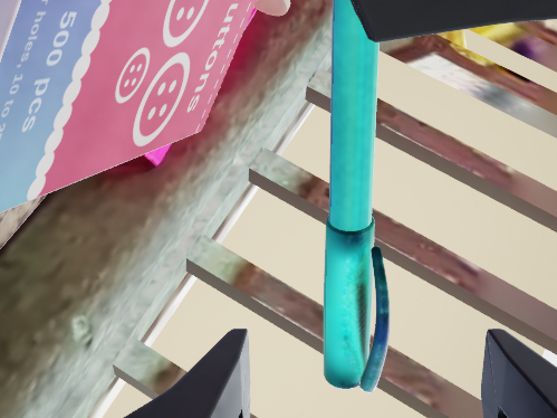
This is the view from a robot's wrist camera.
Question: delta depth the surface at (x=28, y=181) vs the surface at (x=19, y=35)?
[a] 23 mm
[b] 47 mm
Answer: [b] 47 mm

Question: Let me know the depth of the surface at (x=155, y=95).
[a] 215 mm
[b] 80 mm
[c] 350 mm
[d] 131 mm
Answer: [c] 350 mm

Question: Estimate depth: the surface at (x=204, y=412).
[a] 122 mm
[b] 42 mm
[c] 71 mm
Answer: [a] 122 mm

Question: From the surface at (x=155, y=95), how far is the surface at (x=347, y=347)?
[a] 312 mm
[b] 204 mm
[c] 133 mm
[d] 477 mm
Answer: [c] 133 mm

